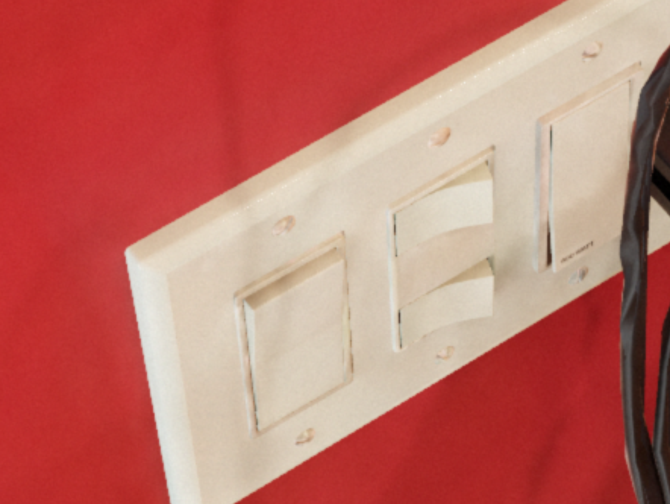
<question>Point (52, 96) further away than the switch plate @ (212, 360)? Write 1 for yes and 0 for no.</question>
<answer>0</answer>
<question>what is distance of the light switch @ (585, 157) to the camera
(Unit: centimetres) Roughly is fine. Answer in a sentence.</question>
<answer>I'd estimate 76 cm.</answer>
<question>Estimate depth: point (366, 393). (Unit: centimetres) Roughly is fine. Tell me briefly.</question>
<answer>78 cm, roughly.</answer>
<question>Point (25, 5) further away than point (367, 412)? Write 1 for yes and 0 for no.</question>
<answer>0</answer>
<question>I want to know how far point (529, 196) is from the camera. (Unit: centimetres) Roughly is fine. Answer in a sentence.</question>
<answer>It's 76 cm away.</answer>
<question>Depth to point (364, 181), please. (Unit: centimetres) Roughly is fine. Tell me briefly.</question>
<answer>71 cm, roughly.</answer>
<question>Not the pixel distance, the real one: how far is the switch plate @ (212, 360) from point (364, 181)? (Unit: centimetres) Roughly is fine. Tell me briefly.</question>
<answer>Close to 6 cm.</answer>
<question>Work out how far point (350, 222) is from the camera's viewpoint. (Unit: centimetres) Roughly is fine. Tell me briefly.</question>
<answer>Maybe 72 cm.</answer>
